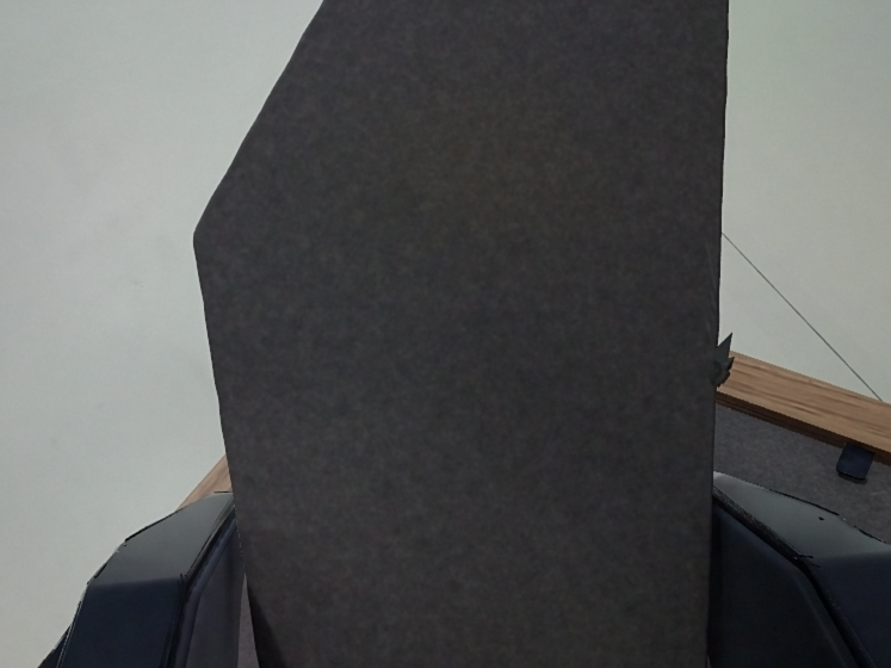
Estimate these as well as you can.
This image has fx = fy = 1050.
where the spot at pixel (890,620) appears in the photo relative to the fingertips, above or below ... Below.
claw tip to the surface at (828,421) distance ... 74mm.
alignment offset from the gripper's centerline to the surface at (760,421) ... Right: 49mm; down: 18mm.
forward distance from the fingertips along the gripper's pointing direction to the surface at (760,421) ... 45mm.
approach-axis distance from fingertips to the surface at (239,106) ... 349mm.
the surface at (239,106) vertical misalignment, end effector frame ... Down: 50mm.
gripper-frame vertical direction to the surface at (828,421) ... Down.
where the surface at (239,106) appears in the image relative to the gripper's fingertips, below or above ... Above.
